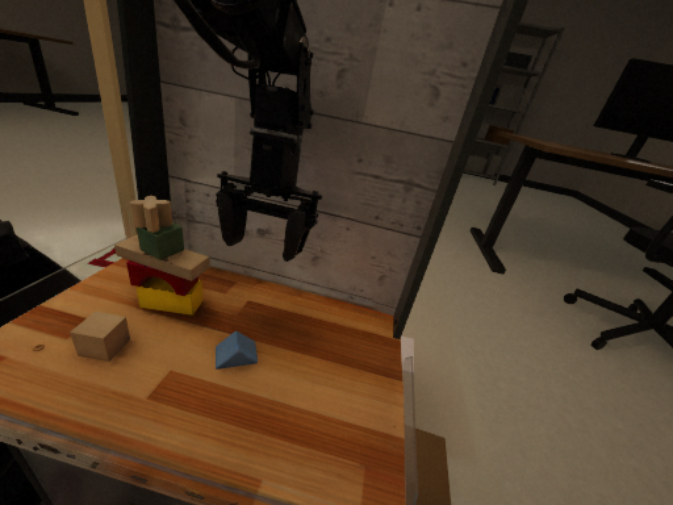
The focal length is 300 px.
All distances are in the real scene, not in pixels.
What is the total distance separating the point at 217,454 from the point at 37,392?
157mm

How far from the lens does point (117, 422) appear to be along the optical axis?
9.08 inches

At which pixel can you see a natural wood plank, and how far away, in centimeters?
(183, 266), 29.3 centimeters

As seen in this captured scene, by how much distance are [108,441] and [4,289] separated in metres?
0.363

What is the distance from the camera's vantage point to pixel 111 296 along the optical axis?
0.344 metres

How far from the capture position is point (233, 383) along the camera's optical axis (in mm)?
276

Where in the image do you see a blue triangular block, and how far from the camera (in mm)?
(232,349), 290 mm

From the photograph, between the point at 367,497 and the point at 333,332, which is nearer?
the point at 367,497

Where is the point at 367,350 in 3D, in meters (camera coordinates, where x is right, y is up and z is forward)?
(0.035, -0.112, 0.341)

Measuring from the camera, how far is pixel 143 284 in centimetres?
32.5

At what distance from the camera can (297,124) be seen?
0.830 ft

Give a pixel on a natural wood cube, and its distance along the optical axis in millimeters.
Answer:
[101, 337], 260 millimeters

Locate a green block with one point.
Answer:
[167,241]

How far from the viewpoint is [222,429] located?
24.0 cm

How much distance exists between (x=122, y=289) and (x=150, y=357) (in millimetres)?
119

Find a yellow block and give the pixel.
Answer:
(155,287)

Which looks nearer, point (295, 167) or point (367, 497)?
point (367, 497)

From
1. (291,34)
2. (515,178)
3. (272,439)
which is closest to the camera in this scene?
(291,34)

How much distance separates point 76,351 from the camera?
0.270m

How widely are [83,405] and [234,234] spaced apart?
0.591ft

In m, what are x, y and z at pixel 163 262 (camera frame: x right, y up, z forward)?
(-0.172, -0.010, 0.296)

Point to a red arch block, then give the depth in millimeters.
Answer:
[136, 271], 309 millimeters

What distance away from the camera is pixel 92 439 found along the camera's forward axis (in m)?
0.218
